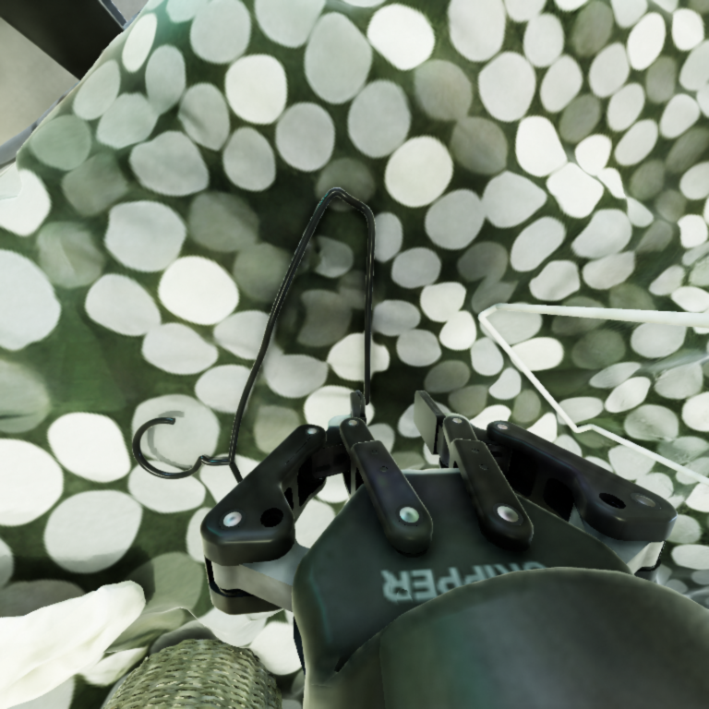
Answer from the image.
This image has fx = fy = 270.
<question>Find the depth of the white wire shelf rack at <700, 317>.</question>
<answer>0.115 m</answer>
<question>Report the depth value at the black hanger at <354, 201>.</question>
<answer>0.204 m</answer>
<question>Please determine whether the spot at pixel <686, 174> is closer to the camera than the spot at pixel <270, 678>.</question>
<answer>yep</answer>
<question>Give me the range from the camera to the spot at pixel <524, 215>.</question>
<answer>0.204 m</answer>
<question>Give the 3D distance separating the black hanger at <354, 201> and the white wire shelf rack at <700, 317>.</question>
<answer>0.201 m</answer>
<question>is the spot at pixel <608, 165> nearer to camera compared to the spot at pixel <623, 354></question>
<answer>yep</answer>
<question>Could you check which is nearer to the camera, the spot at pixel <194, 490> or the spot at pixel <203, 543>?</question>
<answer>the spot at pixel <203, 543></answer>
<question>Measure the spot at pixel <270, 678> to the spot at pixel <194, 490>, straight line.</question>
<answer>0.259 m</answer>
